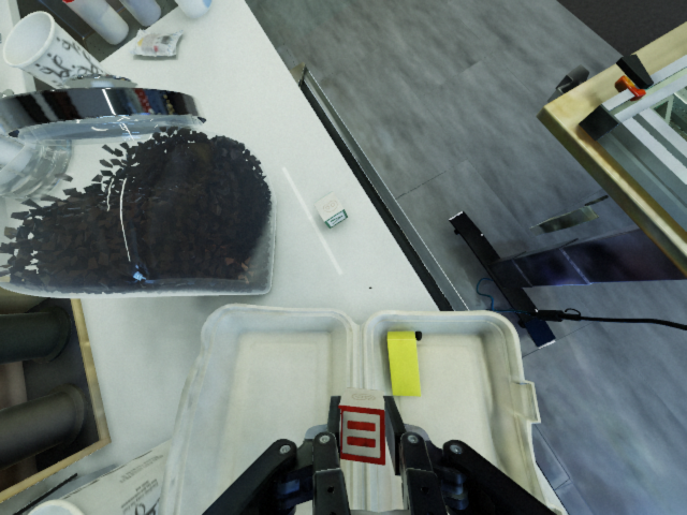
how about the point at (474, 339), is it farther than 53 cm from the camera No
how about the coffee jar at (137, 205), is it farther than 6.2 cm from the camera Yes
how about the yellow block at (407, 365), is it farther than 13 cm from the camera Yes
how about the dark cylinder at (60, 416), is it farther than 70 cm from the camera No
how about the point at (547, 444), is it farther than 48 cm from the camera Yes
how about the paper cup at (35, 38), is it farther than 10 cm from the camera Yes
